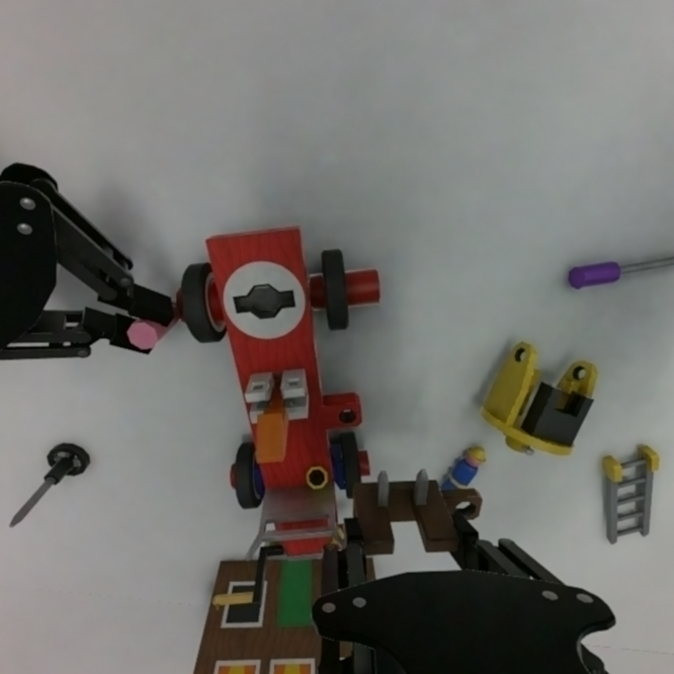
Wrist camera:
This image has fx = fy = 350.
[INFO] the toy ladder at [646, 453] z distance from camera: 301 mm
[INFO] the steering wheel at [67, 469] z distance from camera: 266 mm
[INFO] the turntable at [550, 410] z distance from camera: 224 mm
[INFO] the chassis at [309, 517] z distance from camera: 224 mm
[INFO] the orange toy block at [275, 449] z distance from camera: 161 mm
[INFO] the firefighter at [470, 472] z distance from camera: 289 mm
